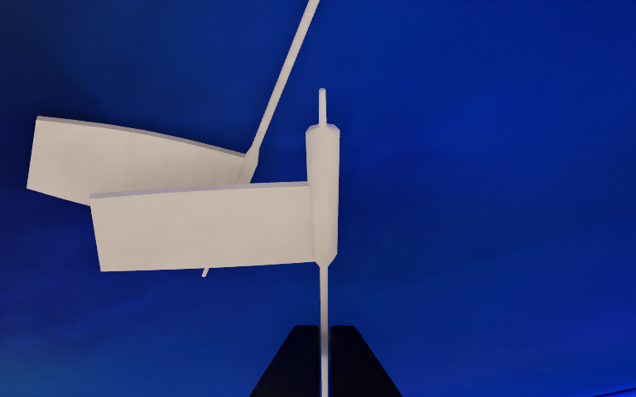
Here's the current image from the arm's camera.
Operator: Let me know the depth of the white tabbed rod at (275, 220). No need to be exact.
Robot: 8cm.
Operator: Let me know the depth of pixel (421, 358). No need to be exact.
Robot: 14cm.
Operator: Let me know the depth of pixel (571, 152). No need to be exact.
Robot: 9cm.
Operator: Let me know the depth of pixel (218, 374). No need to be exact.
Robot: 14cm.
Operator: Let me know the depth of pixel (60, 296). No need to be exact.
Robot: 12cm.
